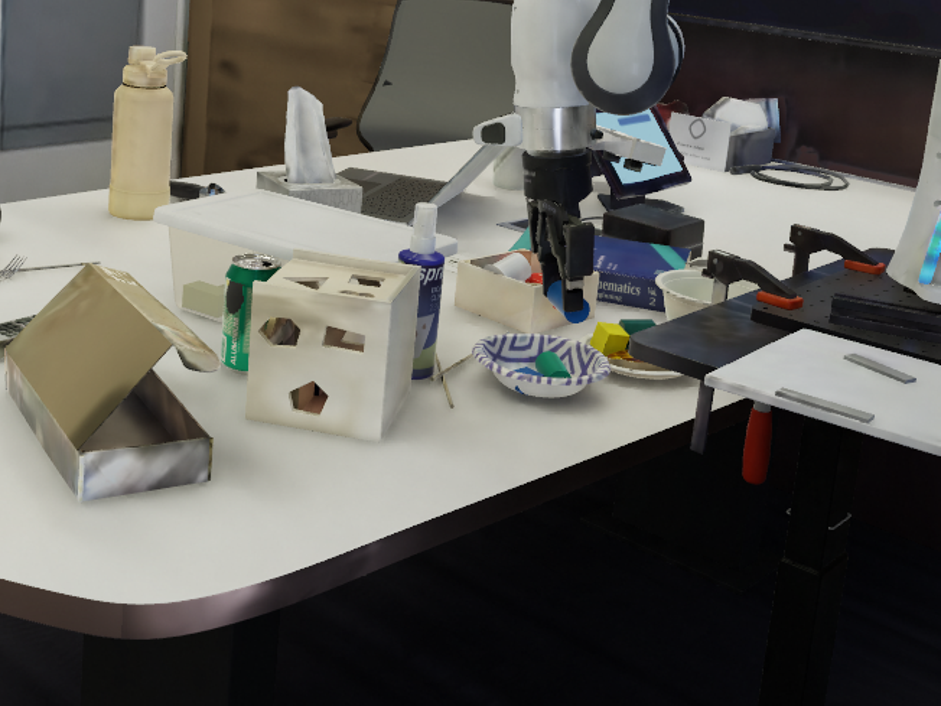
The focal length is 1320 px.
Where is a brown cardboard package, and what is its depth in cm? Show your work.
Pixel: (58, 370)
Edge pixels: (56, 469), (187, 326)
Apparent size = √((187 − 56)² + (469 − 326)²) = 194 px
Real size ≈ 16.5 cm
Distance from the camera = focal length × real size ÷ apparent size = 1320 × 16.5 ÷ 194 = 112.3 cm
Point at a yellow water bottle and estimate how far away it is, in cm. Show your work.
Pixel: (142, 85)
Edge pixels: (133, 220), (154, 47)
Apparent size = √((154 − 133)² + (220 − 47)²) = 174 px
Real size ≈ 26.6 cm
Distance from the camera = focal length × real size ÷ apparent size = 1320 × 26.6 ÷ 174 = 201.8 cm
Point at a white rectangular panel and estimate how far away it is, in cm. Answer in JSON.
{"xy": [843, 389], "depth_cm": 107.5}
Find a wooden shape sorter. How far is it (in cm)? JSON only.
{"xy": [374, 371], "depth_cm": 126.5}
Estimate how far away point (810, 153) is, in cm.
292.4
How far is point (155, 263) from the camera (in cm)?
180.3
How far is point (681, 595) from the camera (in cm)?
253.6
